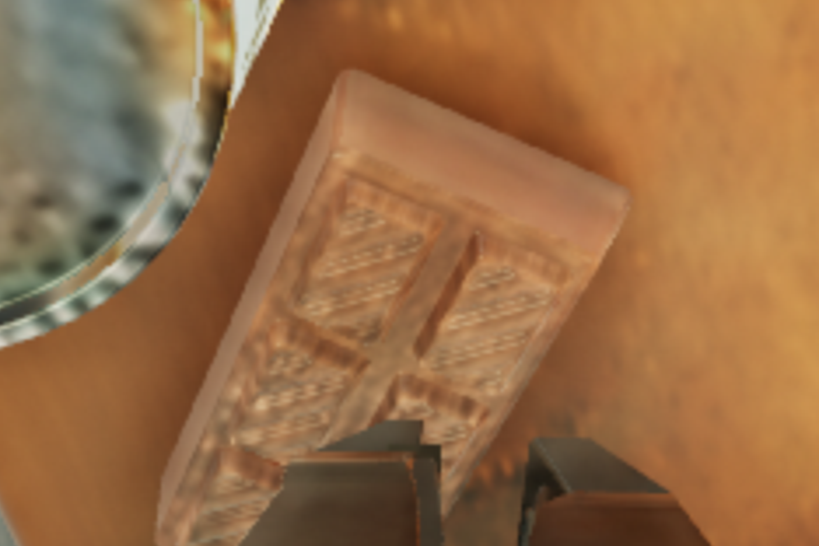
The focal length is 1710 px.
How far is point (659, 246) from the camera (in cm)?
17.7
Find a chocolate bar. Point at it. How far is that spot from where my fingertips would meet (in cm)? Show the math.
Where the fingertips would meet: pixel (481, 514), depth ≈ 14.4 cm
Chocolate bar: pixel (400, 194), depth ≈ 16.2 cm
Ahead = object depth - fingertip depth = 16.2 - 14.4 = 1.8 cm
Right of the fingertips ≈ -0.8 cm
Down from the fingertips ≈ -2.8 cm
Total distance = √(ahead² + right² + down²) = √(1.8² + (-0.8)² + (-2.8)²) = 3.4 cm
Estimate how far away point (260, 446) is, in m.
0.181
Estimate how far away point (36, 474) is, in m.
0.209
